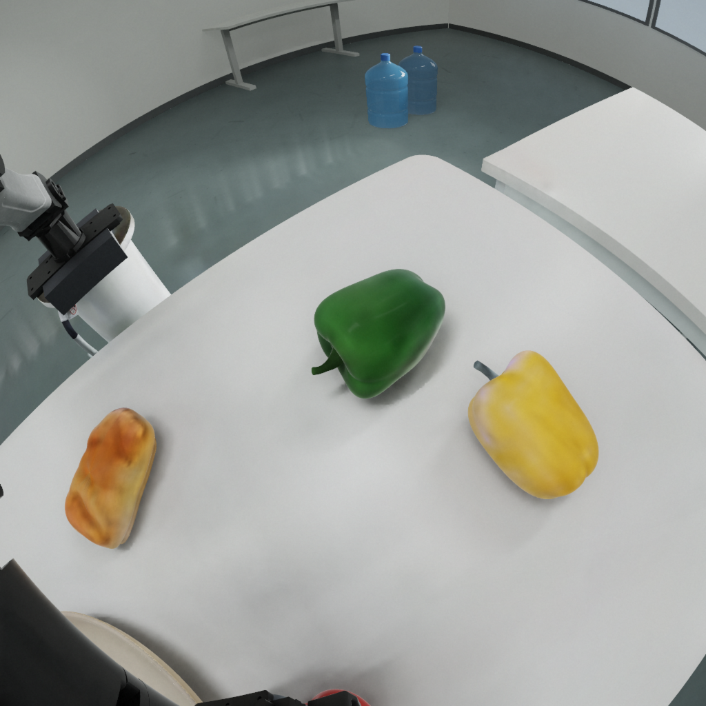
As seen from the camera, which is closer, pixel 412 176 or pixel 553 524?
pixel 553 524

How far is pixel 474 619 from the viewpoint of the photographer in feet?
0.58

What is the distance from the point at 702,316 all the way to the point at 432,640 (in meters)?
0.54

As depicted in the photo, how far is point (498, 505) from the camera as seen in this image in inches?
8.37

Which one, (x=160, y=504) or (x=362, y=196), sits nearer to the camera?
(x=160, y=504)

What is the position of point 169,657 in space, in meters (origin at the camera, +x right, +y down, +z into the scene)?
(-0.133, 0.221, 0.170)

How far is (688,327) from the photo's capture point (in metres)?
0.39

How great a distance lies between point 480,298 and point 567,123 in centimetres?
69.0

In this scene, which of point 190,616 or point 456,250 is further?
point 456,250

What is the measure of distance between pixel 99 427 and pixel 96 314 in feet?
1.47

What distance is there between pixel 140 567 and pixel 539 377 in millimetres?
307

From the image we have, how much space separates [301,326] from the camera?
11.64 inches

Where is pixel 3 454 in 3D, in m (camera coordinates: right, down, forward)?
(-0.394, 0.115, 0.256)

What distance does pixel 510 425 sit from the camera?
0.18 metres

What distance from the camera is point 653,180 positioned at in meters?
0.49

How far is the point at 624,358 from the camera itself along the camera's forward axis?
25.2 centimetres

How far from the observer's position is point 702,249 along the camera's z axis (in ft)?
1.31
